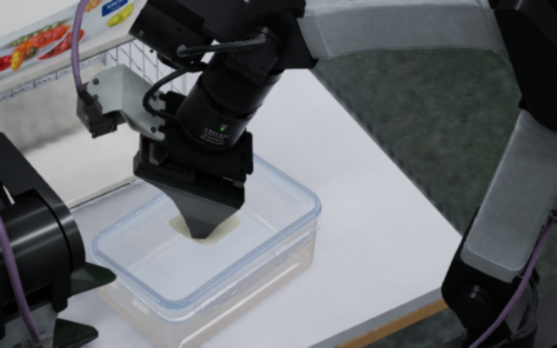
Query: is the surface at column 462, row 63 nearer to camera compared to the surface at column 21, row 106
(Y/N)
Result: N
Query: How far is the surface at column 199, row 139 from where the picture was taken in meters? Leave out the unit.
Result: 1.84
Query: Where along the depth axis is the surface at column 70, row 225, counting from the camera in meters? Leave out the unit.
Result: 1.50
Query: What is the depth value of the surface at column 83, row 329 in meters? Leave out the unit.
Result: 1.92
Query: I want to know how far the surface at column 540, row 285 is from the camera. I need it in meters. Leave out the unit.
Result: 2.83
